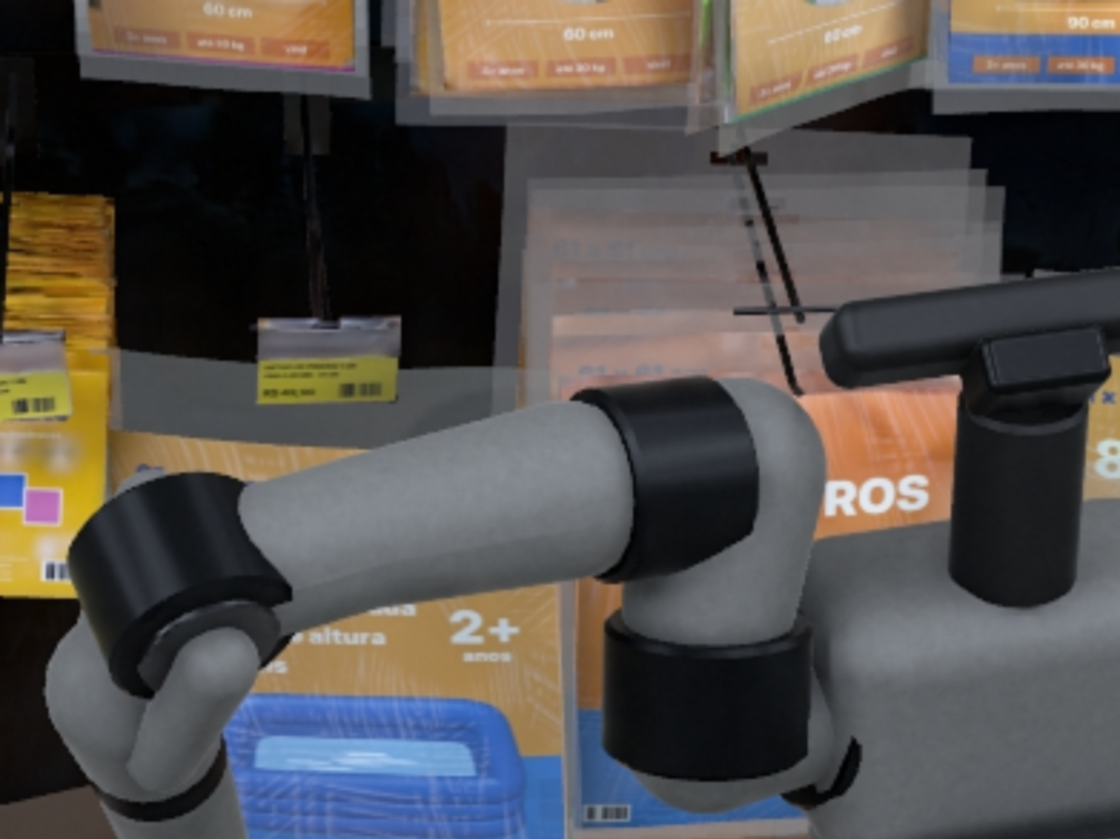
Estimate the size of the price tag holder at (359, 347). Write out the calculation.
Real span ~ 7.7 cm
Edges: (258, 362), (397, 359)
Apparent span = sqrt((397 - 258)**2 + (362 - 359)**2) = 139 px
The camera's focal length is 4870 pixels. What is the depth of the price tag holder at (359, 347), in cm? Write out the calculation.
Distance from the camera = focal length * real span / apparent span = 4870 * 7.7 / 139 = 269.8 cm
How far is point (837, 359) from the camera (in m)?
2.165
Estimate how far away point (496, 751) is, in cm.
283.2
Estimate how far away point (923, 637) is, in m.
2.213
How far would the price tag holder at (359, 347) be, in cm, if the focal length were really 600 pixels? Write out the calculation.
Distance from the camera = focal length * real span / apparent span = 600 * 7.7 / 139 = 33.2 cm
